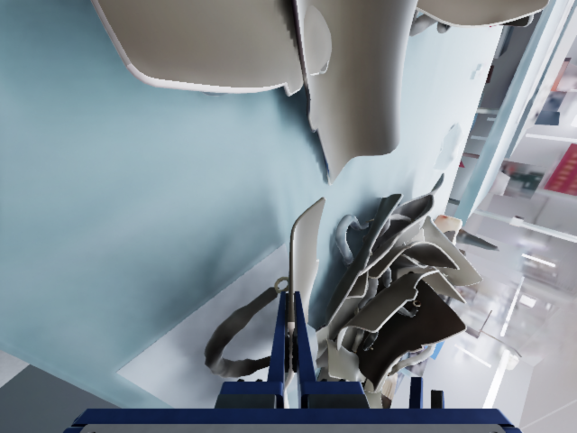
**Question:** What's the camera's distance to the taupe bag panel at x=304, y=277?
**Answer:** Depth: 30.4 centimetres.

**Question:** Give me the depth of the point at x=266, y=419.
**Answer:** About 8.4 centimetres from the camera.

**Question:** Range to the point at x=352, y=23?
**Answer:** I'd estimate 21.0 centimetres.

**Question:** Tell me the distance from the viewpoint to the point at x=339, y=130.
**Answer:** I'd say 31.7 centimetres.

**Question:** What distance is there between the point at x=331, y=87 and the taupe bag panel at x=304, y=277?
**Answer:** About 22.3 centimetres apart.

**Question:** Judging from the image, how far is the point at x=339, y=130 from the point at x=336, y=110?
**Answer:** Somewhere around 3.1 centimetres.

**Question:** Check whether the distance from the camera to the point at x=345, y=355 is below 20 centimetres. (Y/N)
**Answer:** N.

